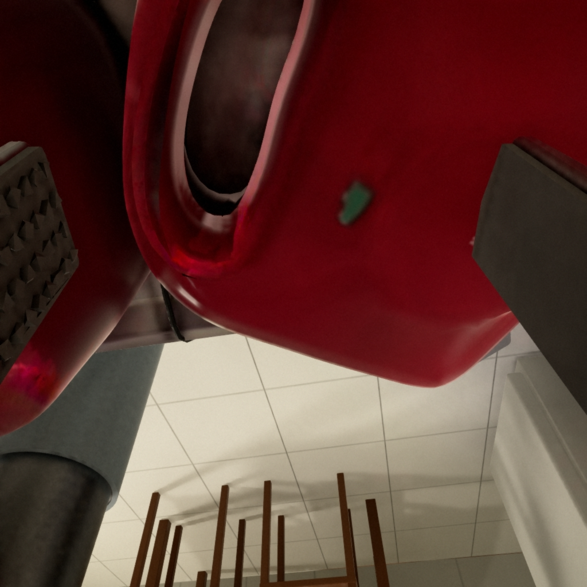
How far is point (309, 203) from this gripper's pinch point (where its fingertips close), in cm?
7.8

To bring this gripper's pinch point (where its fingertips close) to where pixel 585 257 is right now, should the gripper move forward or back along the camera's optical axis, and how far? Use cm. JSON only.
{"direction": "back", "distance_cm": 2.8}

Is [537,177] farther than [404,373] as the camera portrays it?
No

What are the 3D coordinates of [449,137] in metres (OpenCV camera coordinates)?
(0.050, -0.050, 0.142)

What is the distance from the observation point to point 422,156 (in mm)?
146

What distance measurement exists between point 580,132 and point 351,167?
73mm

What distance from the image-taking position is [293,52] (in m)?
0.164

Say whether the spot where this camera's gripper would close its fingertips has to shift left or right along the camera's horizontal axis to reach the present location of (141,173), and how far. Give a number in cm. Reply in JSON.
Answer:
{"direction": "left", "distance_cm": 5.2}

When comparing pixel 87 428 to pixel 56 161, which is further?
pixel 87 428

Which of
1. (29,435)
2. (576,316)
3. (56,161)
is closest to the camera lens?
(576,316)

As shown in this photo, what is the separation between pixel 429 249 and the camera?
0.167m

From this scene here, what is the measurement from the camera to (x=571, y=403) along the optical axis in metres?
1.434

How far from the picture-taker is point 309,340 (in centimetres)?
21.3

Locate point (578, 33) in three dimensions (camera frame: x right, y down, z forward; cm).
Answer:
(8.4, -7.7, 13.2)

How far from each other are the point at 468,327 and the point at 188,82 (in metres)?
0.153

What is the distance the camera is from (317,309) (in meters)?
0.197

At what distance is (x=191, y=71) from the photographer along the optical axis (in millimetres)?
165

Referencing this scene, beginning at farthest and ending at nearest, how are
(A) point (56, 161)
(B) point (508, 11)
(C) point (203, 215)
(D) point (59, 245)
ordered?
(C) point (203, 215) → (A) point (56, 161) → (B) point (508, 11) → (D) point (59, 245)

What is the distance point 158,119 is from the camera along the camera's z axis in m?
0.150

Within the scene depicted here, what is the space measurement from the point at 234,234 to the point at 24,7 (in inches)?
4.28

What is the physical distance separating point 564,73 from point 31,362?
19.7 centimetres

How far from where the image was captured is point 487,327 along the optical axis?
0.204 m

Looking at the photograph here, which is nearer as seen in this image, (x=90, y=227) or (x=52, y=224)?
(x=52, y=224)

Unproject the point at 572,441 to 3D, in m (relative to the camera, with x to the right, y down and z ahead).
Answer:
(0.837, 0.442, 1.335)

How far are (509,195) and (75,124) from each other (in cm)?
15.7

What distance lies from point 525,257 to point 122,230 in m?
0.180

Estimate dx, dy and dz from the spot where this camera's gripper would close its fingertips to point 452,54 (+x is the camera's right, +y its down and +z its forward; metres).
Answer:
(0.051, -0.054, 0.045)
